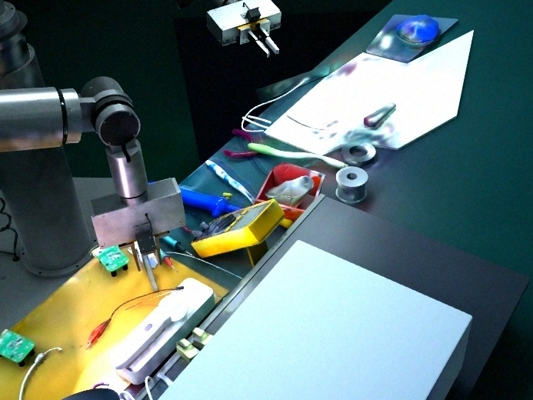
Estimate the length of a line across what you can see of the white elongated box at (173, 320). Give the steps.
Real span ≈ 19.6 cm
Endpoints: (125, 378), (205, 284)
Apparent span = sqrt((205 - 125)^2 + (378 - 284)^2) = 123 px
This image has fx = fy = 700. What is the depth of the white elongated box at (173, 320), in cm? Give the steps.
Distance from the camera = focal length * real span / apparent span = 700 * 19.6 / 123 = 111.5 cm
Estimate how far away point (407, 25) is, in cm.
176.1
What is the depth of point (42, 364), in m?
1.093
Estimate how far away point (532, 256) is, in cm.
119.7
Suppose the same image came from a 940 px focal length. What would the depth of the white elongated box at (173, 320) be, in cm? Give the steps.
Distance from the camera = focal length * real span / apparent span = 940 * 19.6 / 123 = 149.8 cm
